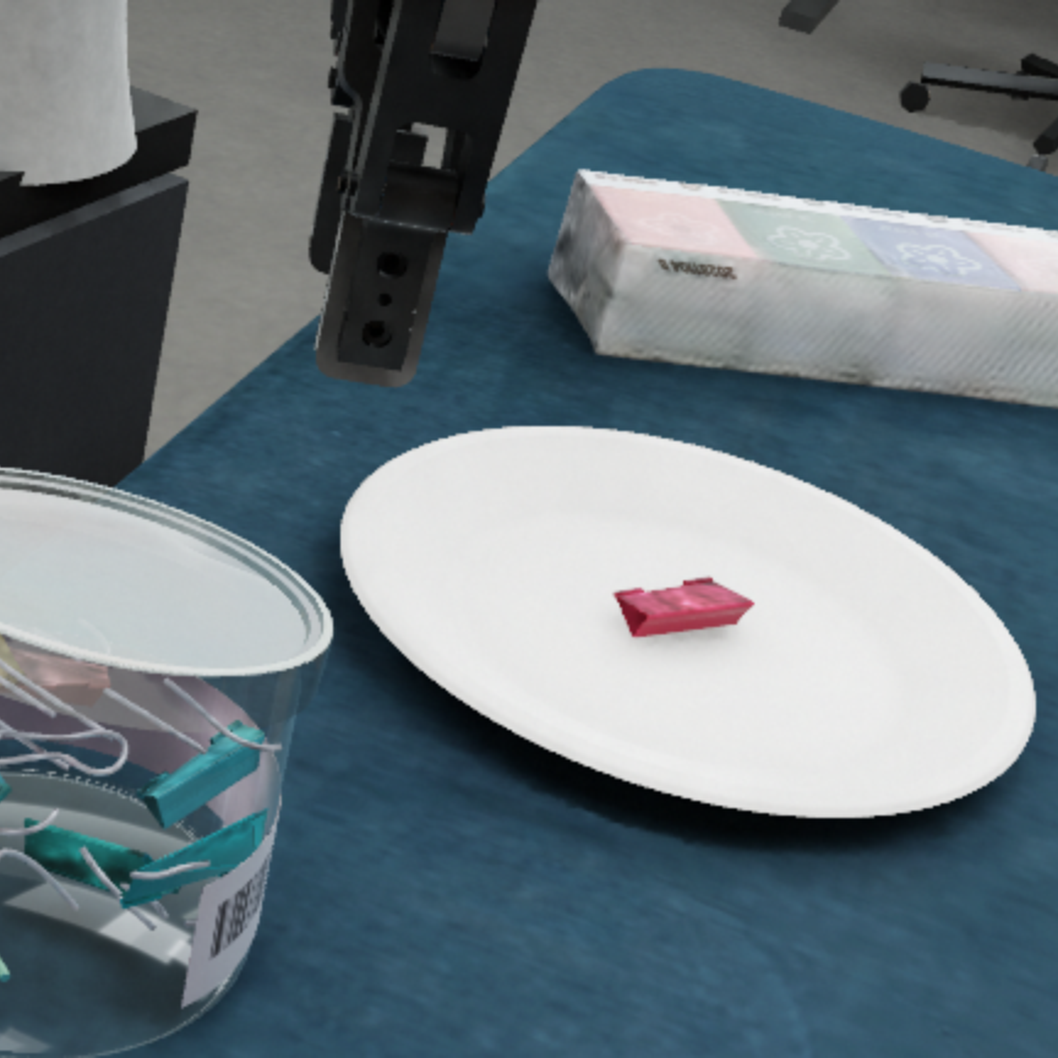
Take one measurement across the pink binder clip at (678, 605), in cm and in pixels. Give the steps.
True size ≈ 3.7 cm
Opposite edges: (622, 613), (743, 597)
Apparent size = √((743 − 622)² + (613 − 597)²) = 122 px
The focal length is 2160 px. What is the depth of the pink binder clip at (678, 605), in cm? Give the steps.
Distance from the camera = focal length × true size / apparent size = 2160 × 3.7 / 122 = 65.5 cm
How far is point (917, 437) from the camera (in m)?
0.80
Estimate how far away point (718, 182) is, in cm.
102.7
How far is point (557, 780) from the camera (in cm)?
55.8
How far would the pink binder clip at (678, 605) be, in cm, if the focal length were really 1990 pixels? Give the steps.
Distance from the camera = focal length × true size / apparent size = 1990 × 3.7 / 122 = 60.4 cm
